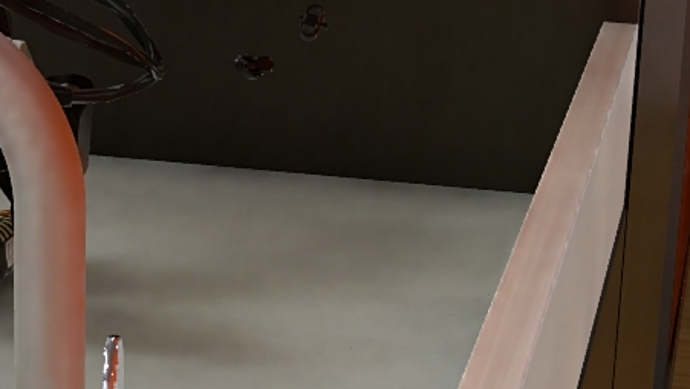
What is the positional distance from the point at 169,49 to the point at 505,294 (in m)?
0.572

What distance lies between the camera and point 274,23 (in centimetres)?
133.8

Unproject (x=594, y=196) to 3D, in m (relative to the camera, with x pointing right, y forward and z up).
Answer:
(0.111, 1.027, -0.001)

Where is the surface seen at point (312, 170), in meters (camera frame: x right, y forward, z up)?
(-0.019, 1.356, 0.014)

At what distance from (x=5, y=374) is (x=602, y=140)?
28.6cm

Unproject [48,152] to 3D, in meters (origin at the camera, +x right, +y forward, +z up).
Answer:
(-0.072, 0.561, 0.010)

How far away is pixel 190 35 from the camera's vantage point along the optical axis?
134.9cm

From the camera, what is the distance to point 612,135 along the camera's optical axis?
1.135 metres

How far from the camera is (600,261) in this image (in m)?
1.131

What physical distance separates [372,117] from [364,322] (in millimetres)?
262

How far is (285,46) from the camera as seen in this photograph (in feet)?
4.397

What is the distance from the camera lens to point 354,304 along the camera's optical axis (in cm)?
112.7

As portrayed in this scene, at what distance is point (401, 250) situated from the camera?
1.217 metres

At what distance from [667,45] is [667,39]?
14mm

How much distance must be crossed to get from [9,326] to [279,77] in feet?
1.061

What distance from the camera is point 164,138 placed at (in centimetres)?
136.8

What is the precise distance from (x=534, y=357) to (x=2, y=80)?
10.49 inches

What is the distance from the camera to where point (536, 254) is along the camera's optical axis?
86.5cm
